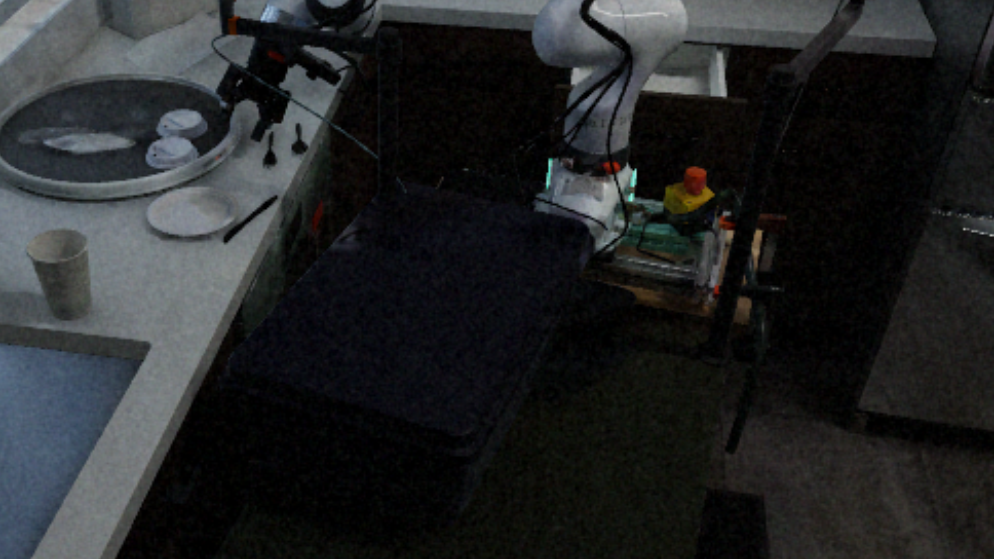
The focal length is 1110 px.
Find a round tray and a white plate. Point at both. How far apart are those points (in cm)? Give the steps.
Round tray: pixel (107, 179), depth ≈ 189.4 cm
White plate: pixel (202, 206), depth ≈ 186.5 cm
Gap in the image plane ≈ 17.3 cm
Depth gap = 189.4 − 186.5 = 2.9 cm
Total distance = √(gap in the image plane² + depth gap²) = √(17.3² + 2.9²) = 17.5 cm
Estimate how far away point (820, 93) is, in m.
2.475
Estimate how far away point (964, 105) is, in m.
2.147
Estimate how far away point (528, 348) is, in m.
1.544
